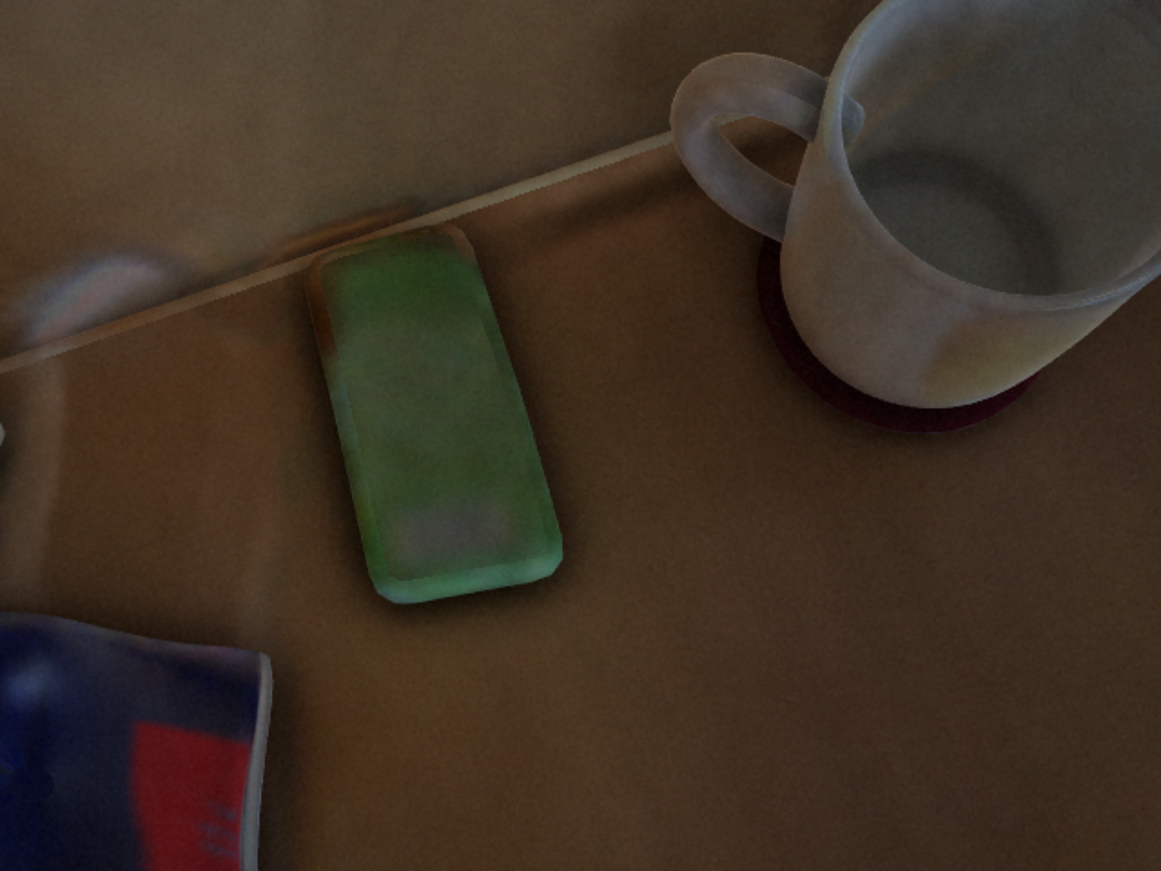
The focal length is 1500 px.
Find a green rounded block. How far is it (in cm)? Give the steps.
Location: (483, 487)
Endpoints: (385, 236), (474, 591)
Size in the image = √((474 - 385)² + (591 - 236)²) = 366 px
Real size ≈ 9.8 cm
Depth = focal length × real size / size in the image = 1500 × 9.8 / 366 = 40.2 cm
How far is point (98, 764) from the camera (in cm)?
34.1
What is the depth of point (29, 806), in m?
0.34
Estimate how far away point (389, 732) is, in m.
0.37
